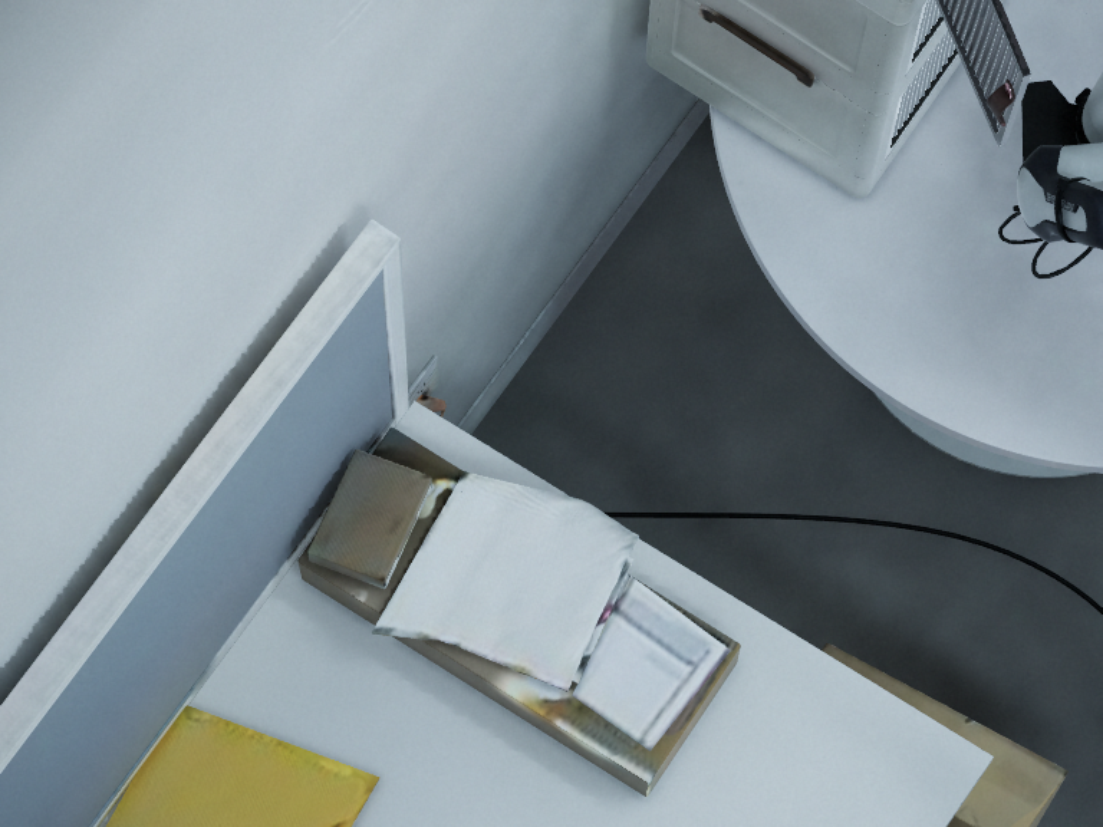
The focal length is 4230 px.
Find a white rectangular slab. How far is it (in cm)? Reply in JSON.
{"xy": [636, 691], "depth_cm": 447.6}
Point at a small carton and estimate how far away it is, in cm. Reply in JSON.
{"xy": [362, 523], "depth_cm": 448.7}
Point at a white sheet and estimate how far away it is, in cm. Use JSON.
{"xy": [519, 556], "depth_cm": 450.6}
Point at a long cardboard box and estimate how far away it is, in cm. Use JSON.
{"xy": [545, 704], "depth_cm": 447.4}
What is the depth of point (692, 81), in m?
4.725
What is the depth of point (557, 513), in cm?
451.8
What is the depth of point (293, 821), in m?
4.518
